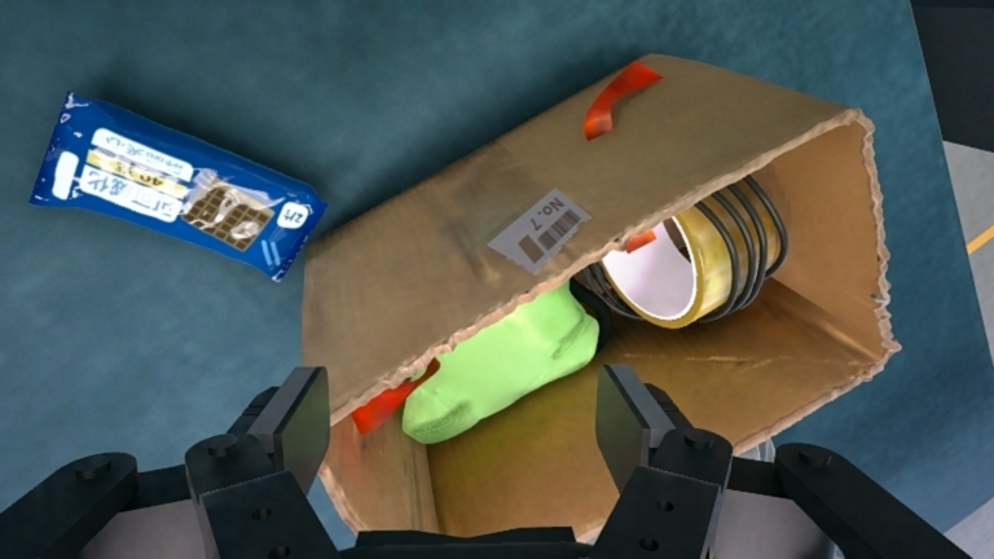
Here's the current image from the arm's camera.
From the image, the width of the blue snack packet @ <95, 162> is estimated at 2.0 inches.
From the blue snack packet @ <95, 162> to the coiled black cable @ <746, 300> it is 12.2 inches.
